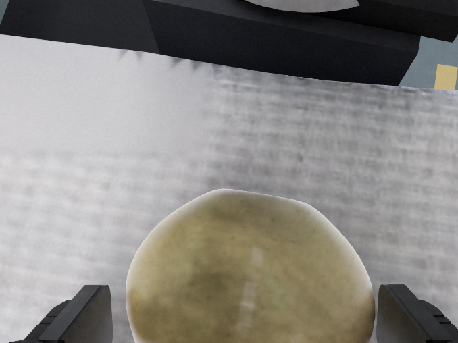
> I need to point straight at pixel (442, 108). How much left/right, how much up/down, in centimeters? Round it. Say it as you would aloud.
right nine centimetres, up six centimetres
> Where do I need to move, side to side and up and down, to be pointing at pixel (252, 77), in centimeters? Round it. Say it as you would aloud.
right zero centimetres, up eight centimetres
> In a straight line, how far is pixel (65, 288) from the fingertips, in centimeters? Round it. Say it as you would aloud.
eight centimetres
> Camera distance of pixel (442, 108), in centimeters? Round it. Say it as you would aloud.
twenty-one centimetres
